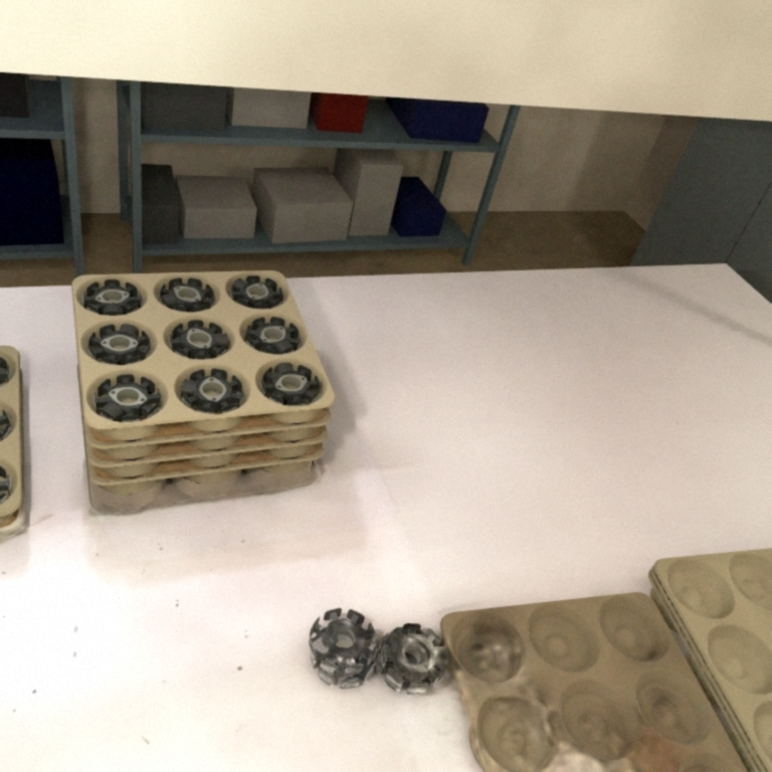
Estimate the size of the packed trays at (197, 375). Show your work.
Physical size ~ 34.0 cm
Edge pixels: (80, 387), (321, 364)
Size in the image = sqrt((321 - 80)**2 + (387 - 364)**2) = 242 px
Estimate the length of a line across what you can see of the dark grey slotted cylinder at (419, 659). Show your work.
Physical size ~ 8.5 cm
Edge pixels: (383, 645), (446, 670)
Size in the image = sqrt((446 - 383)**2 + (670 - 645)**2) = 68 px
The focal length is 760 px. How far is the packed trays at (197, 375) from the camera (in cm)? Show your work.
Distance = focal length * physical size / size in the image = 760 * 34.0 / 242 = 106.8 cm
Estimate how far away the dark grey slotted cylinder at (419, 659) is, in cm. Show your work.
Distance = focal length * physical size / size in the image = 760 * 8.5 / 68 = 95.0 cm
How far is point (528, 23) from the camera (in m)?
0.94
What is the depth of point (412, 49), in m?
0.91
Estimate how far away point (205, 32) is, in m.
0.82
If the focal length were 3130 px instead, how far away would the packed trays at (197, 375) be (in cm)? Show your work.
Distance = focal length * physical size / size in the image = 3130 * 34.0 / 242 = 439.8 cm
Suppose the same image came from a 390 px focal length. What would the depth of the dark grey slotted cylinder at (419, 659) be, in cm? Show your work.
Distance = focal length * physical size / size in the image = 390 * 8.5 / 68 = 48.8 cm
